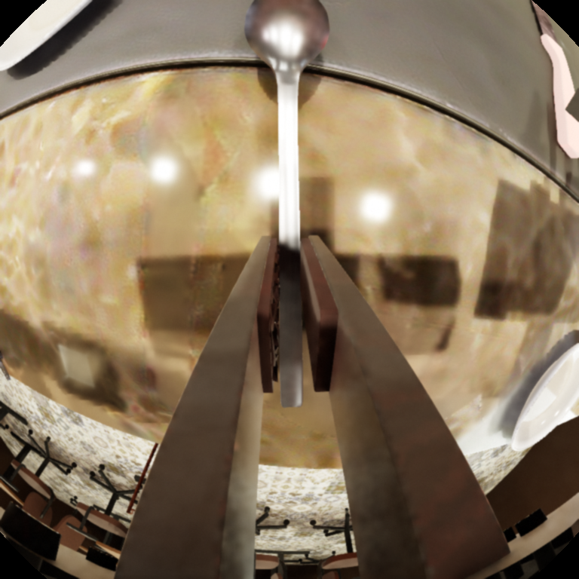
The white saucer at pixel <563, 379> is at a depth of 6 in.
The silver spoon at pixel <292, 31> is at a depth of 2 in.
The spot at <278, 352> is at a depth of 5 in.
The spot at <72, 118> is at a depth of 4 in.
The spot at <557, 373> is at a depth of 6 in.
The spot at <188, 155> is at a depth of 4 in.
